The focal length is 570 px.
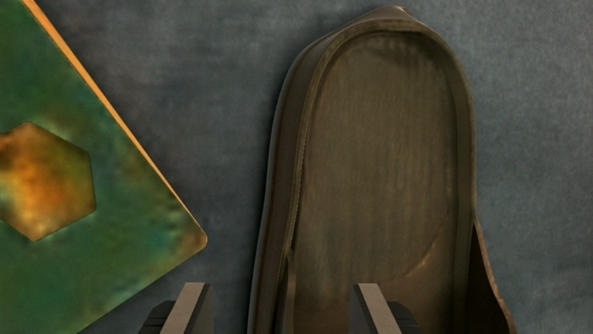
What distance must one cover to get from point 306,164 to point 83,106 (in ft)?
0.296

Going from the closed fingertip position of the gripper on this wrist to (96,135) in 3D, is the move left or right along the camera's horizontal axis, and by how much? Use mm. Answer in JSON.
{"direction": "left", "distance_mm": 68}

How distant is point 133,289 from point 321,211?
0.083 m

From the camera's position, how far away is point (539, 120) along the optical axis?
1.038 ft

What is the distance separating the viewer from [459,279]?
27.3 centimetres

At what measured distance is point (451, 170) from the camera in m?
0.269

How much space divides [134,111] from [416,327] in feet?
0.503

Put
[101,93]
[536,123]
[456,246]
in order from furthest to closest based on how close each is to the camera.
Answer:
[536,123], [456,246], [101,93]

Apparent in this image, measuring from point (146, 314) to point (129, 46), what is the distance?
11.3 cm

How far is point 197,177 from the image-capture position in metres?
0.248

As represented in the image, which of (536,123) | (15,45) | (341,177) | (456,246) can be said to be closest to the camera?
(15,45)

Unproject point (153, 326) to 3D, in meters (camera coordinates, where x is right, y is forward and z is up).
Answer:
(-0.033, 0.133, -0.037)

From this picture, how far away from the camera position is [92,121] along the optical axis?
203mm

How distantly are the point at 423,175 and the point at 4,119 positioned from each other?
0.174 m

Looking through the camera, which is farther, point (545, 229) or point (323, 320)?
point (545, 229)

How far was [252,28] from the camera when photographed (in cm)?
25.3

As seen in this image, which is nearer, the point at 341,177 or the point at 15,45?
the point at 15,45

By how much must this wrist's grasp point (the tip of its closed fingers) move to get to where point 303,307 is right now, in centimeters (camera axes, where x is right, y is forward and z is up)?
(0.7, 9.6, -1.9)

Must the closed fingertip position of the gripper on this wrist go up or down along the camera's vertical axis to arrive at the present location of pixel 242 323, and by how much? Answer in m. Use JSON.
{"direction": "down", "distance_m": 0.029}

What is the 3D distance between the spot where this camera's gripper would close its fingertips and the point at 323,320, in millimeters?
105

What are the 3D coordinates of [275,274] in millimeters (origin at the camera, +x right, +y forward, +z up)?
(-8, 232, -44)

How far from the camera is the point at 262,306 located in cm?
24.4

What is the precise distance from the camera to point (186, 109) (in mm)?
244

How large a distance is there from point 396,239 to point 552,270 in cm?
12.4

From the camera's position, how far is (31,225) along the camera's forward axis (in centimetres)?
19.9

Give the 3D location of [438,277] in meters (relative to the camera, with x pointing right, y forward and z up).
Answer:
(0.068, 0.274, -0.053)

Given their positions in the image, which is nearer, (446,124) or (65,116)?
(65,116)
